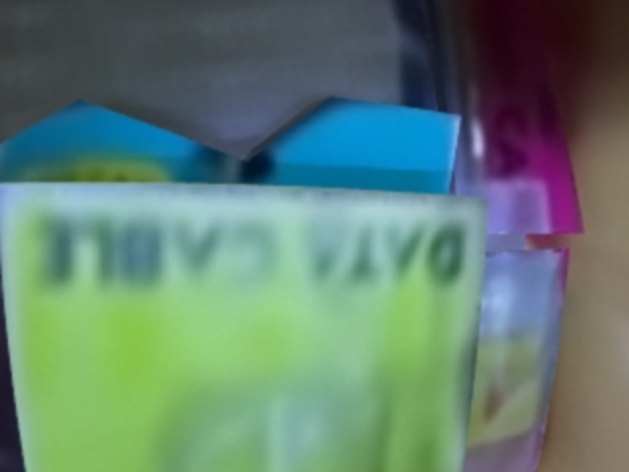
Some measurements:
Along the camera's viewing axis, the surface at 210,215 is 9.0 cm out.
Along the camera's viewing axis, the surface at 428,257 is 10.3 cm out.
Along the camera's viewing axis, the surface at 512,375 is 16.6 cm out.
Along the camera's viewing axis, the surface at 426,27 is 18.7 cm out.
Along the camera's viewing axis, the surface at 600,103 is 16.0 cm out.
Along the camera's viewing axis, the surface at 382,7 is 17.9 cm out.
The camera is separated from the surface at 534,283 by 16.1 cm.
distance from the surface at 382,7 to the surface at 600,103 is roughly 6.9 cm
